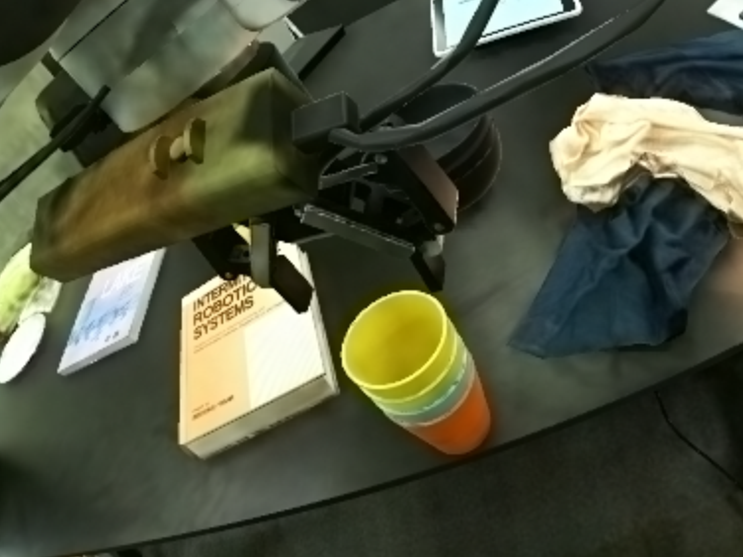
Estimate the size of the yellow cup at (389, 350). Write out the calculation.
Actual span ~ 7.7 cm
Edge pixels: (346, 372), (448, 321)
Apparent span = sqrt((448 - 346)**2 + (372 - 321)**2) = 114 px
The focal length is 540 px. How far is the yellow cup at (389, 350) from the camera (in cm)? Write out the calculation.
Depth = focal length * actual span / apparent span = 540 * 7.7 / 114 = 36.5 cm
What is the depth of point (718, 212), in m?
0.399
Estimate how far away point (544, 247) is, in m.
0.517
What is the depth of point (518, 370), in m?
0.452
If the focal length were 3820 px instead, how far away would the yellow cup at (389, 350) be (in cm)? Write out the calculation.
Depth = focal length * actual span / apparent span = 3820 * 7.7 / 114 = 258.0 cm
